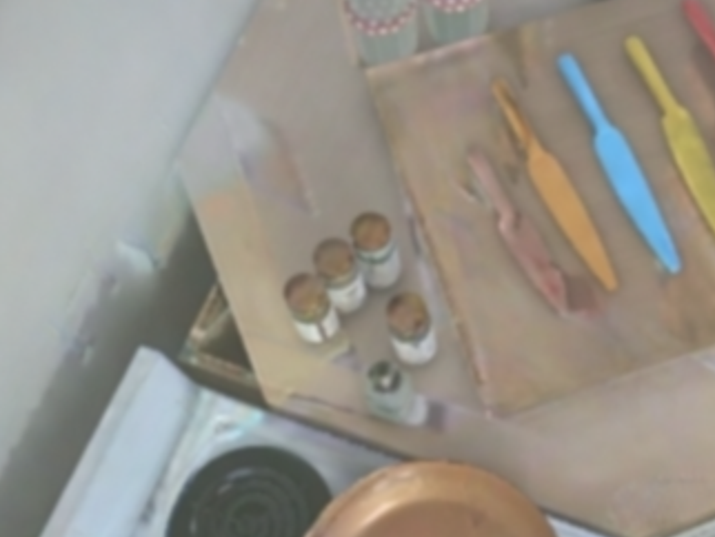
1. What's the length of the vector from the yellow kitchen knife @ column 702, row 183 to the spot at column 269, row 480, in feet?
roughly 2.0 ft
2. At what distance from the camera does the spot at column 522, row 118 appear, in feet?
About 4.8 ft from the camera.
3. Tell me how far into the scene the yellow kitchen knife @ column 702, row 183 sits, measured from the camera. [feet]
Its depth is about 4.6 ft.
